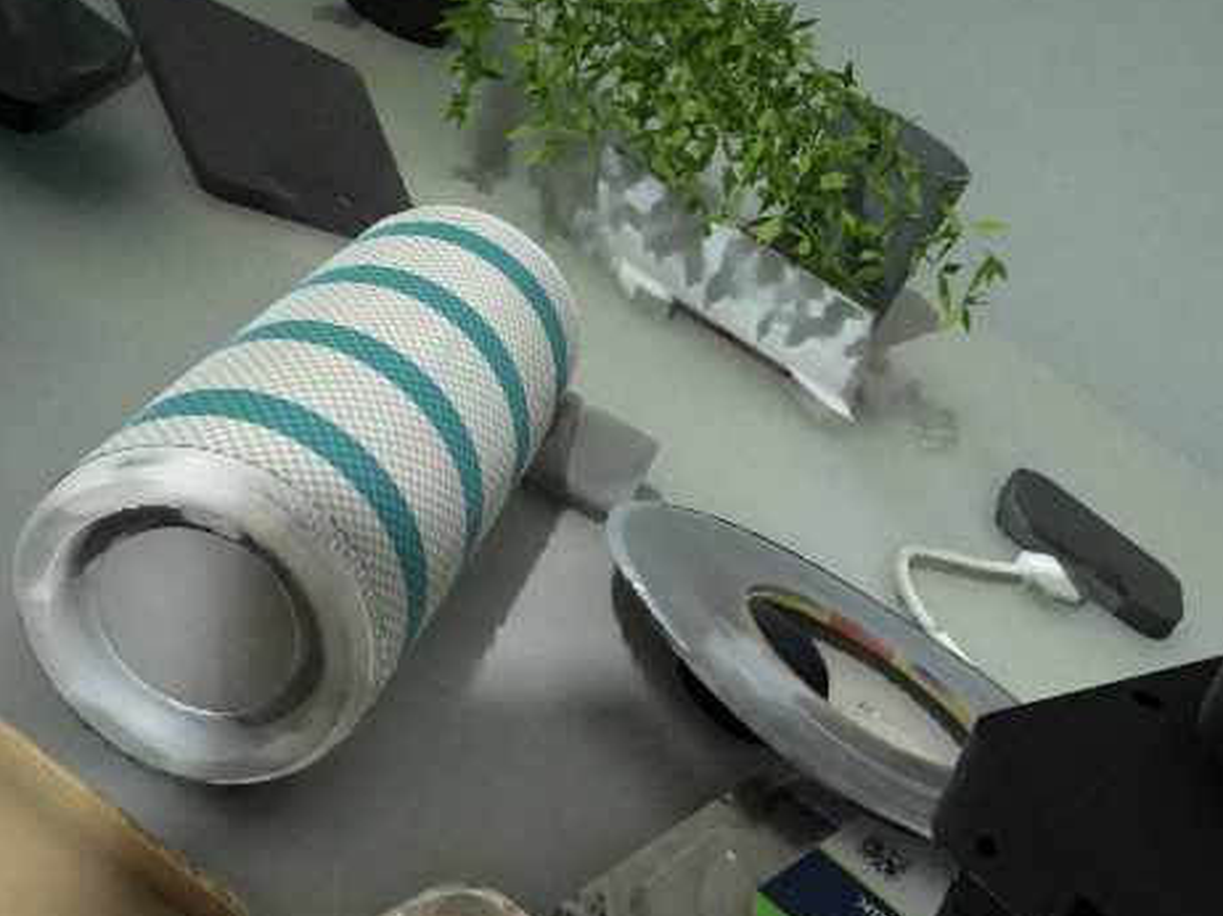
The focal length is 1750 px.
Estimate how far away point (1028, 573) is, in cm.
62.1
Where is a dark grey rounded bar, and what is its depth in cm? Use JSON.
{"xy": [1121, 562], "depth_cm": 66.0}
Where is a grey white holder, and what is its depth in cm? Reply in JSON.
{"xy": [763, 311], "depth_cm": 65.9}
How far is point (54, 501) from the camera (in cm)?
31.8
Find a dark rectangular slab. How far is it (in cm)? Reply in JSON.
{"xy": [226, 70], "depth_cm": 61.7}
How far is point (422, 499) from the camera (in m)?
0.35
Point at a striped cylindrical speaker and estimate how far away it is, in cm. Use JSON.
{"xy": [189, 602], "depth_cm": 33.1}
